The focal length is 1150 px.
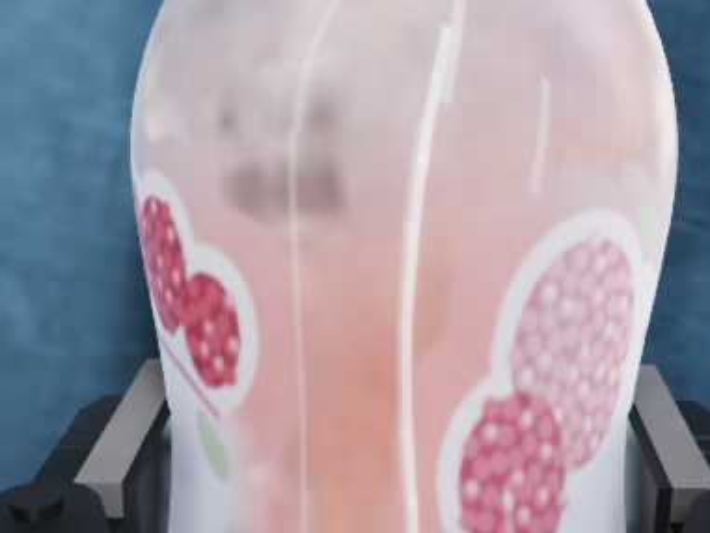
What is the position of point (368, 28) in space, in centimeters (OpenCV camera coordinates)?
(0.1, -2.4, 11.6)

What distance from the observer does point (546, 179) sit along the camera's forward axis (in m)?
0.12

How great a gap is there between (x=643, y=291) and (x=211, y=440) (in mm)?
52

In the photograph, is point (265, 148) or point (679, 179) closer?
point (265, 148)

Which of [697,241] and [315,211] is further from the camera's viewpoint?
[697,241]

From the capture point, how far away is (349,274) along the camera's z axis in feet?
0.38

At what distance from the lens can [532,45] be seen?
0.384 ft

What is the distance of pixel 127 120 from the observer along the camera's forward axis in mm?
183

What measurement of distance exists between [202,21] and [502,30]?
0.108 ft

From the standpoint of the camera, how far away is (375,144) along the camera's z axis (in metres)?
0.11

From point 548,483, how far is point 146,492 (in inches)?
1.69

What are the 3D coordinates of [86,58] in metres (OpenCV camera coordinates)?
(-0.042, -0.033, 0.184)

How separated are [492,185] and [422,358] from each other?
0.75 inches

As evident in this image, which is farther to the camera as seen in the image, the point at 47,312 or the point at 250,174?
the point at 47,312

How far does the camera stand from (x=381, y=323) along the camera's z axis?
4.56 inches

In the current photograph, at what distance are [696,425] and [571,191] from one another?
0.04m

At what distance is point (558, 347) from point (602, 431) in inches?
0.53

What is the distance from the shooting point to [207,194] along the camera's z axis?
12.2 centimetres

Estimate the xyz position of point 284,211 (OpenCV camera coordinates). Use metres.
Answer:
(-0.007, -0.006, 0.117)

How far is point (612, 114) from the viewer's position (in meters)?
0.12

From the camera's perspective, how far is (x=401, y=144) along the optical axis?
0.374 feet
